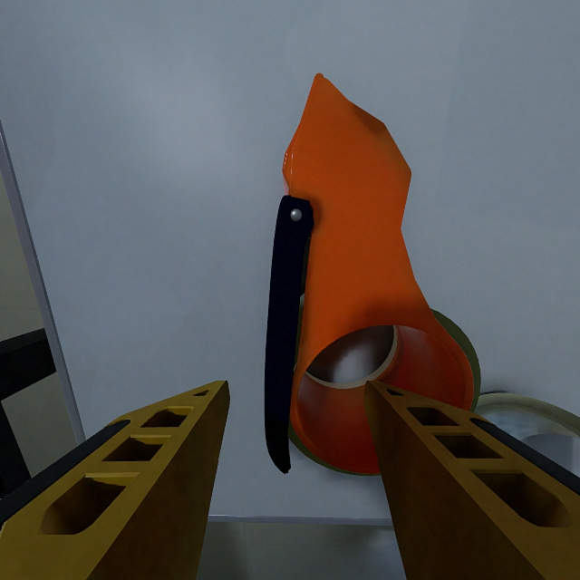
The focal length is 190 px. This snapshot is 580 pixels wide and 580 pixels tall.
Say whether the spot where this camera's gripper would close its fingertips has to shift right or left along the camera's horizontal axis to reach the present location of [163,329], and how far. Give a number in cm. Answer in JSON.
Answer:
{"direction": "left", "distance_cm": 9.7}

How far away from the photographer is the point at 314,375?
146mm

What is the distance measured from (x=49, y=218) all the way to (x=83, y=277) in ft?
0.136

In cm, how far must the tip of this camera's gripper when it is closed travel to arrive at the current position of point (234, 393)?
8.9

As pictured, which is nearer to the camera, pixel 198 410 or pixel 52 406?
pixel 198 410

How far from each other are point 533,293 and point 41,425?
1.975 meters

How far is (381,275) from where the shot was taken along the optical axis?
68 mm

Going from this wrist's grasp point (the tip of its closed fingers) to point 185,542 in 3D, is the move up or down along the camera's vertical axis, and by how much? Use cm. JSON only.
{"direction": "down", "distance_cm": 2.0}

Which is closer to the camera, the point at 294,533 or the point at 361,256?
the point at 361,256

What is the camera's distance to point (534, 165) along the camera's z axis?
113mm

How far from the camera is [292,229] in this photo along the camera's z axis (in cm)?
6.4

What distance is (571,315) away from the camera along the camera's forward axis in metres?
0.133

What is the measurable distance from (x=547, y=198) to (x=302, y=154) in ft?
0.552

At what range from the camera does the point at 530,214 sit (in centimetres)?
11.9

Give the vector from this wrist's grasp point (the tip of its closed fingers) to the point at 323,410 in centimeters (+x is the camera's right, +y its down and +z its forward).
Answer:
(1.7, 2.8, 2.6)

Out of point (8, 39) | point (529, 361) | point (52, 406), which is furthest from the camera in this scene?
point (52, 406)

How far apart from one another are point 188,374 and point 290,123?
18.6cm

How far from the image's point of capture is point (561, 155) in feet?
0.368

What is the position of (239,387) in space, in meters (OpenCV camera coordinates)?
(-0.040, 0.077, 0.149)

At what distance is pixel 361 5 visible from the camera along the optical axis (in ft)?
0.323

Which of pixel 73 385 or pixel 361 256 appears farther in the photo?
pixel 73 385

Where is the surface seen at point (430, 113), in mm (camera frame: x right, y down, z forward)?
(81, -102, 108)

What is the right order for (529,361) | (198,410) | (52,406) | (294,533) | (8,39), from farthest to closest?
1. (294,533)
2. (52,406)
3. (529,361)
4. (8,39)
5. (198,410)

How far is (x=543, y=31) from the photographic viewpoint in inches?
3.93

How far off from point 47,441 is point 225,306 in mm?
1860

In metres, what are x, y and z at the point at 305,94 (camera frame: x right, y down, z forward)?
(0.009, -0.112, 0.107)

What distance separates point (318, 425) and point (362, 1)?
0.736 feet
